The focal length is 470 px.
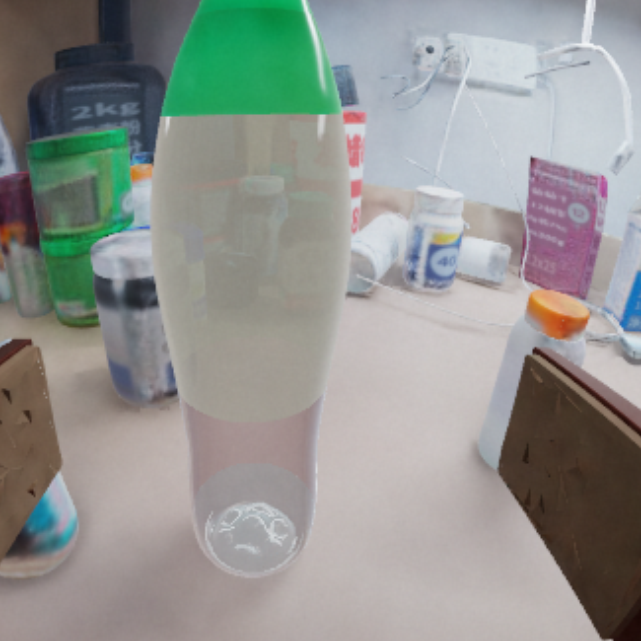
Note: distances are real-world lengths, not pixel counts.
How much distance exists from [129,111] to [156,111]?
47mm

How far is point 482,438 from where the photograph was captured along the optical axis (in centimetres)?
27.1

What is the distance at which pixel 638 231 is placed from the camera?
0.422 metres

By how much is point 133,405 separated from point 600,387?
29.5cm

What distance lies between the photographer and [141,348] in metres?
0.270

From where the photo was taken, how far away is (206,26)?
0.103m

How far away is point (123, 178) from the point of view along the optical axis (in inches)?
14.25

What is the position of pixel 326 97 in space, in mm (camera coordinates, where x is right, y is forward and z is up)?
(3, 113, 59)

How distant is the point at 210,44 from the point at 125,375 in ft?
0.753

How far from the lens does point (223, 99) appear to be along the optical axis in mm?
103

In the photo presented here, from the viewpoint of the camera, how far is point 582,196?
461 mm

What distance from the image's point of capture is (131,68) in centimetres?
49.6

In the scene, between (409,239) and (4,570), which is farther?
(409,239)

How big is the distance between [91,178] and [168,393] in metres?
0.190

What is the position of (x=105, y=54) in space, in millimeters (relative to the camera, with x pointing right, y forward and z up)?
(-260, 485, 349)

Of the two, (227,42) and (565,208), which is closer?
(227,42)

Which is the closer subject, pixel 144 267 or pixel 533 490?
pixel 533 490
